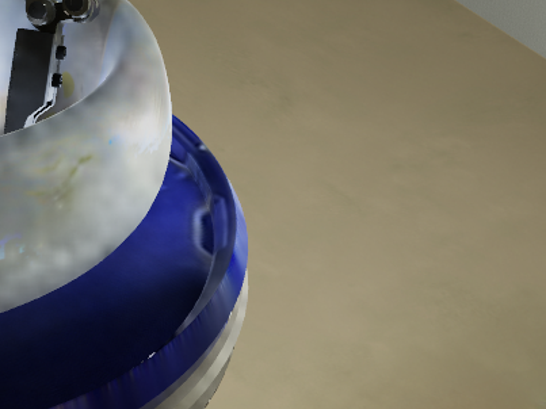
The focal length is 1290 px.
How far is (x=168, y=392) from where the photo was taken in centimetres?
44.1

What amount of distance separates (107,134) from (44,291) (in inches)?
2.31

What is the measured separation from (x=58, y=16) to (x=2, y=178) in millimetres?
75

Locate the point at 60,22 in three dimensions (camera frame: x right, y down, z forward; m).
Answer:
(-0.075, -0.065, 0.454)

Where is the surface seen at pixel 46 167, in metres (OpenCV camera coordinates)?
(-0.073, -0.012, 0.416)

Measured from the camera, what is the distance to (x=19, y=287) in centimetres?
42.9

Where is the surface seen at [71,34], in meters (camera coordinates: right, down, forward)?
(-0.081, -0.068, 0.513)

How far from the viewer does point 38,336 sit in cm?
44.7

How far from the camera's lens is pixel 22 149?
41.1cm

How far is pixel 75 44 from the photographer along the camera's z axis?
51.2 cm

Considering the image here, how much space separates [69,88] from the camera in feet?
1.690

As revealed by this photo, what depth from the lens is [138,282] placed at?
479 mm

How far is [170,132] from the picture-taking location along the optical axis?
489mm

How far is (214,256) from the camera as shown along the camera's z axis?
49.5 centimetres
